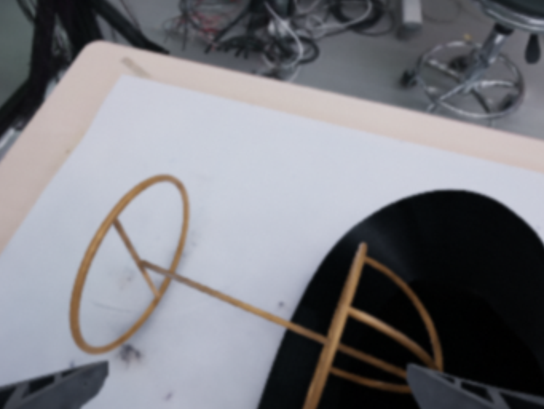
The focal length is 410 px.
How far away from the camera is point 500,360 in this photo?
1.119ft

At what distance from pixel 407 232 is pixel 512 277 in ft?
0.372

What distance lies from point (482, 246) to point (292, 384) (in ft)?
0.704

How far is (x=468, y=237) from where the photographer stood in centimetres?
28.4

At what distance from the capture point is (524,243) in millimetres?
222

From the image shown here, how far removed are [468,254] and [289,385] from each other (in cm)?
20.2

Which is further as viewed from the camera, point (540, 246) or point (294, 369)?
point (294, 369)

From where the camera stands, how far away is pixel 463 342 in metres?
0.355

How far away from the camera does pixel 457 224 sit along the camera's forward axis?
295mm

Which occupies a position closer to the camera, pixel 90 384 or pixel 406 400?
pixel 90 384

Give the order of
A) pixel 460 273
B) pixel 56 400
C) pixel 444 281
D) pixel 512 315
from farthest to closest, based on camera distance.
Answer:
pixel 444 281, pixel 460 273, pixel 512 315, pixel 56 400

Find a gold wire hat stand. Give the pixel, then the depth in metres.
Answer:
(319, 382), 0.240 metres

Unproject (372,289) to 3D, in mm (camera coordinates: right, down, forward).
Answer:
(96, 82, 395)

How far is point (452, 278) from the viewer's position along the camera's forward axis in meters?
0.316

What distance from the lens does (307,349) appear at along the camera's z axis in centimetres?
40.2

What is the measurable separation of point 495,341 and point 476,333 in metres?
0.014

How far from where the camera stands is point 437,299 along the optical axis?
0.356 metres

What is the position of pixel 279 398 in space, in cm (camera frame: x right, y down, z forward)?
(0.7, 17.7, 37.6)
